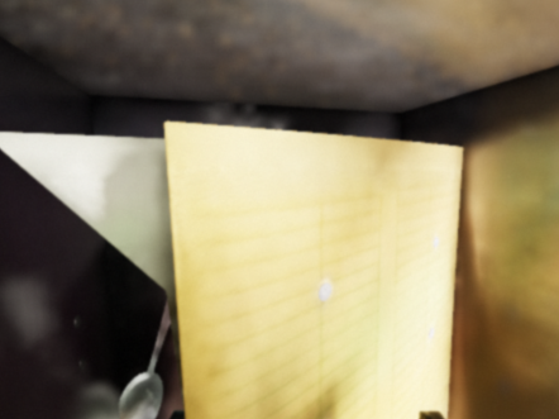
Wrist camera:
horizontal and vertical gripper correction for point (242, 82) (millimetres; count right and down as positive): [-38, -160]
fingertip distance (the spoon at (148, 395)) (millimetres): 198
lateral correction for point (433, 380): right
fingers to point (433, 380) forward along the gripper's pointing direction (millimetres): 96
